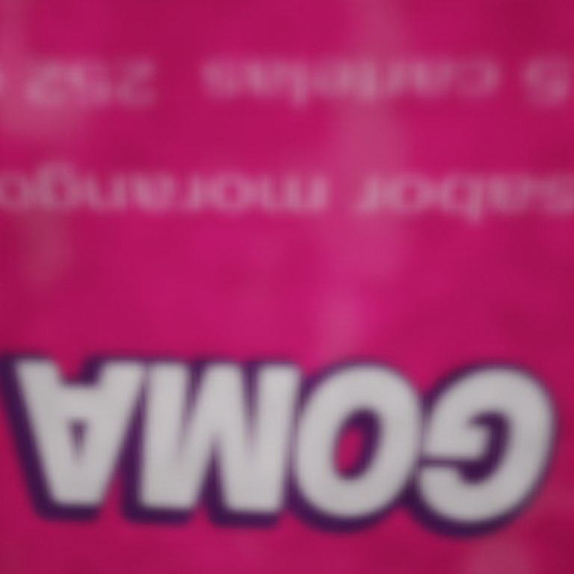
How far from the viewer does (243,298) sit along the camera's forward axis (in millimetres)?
40

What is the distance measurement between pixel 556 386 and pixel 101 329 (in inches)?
1.25

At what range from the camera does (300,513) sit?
0.146ft

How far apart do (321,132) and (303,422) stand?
0.020m

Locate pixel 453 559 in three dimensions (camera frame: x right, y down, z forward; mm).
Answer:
(13, 21, 45)

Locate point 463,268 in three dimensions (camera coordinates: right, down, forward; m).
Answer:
(0.012, -0.001, 0.039)

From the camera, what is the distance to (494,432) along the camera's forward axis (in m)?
0.042

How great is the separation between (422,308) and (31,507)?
0.034m

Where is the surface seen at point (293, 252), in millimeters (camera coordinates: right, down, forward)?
(0, -2, 39)

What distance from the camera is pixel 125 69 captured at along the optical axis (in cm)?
3.7

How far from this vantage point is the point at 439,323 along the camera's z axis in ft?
0.130

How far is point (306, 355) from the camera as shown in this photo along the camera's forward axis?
0.134 ft

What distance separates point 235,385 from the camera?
0.042 m

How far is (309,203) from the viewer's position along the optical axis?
3.8cm

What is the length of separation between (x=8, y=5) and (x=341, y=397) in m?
0.033

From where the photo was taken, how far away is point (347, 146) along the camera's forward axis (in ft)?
0.121
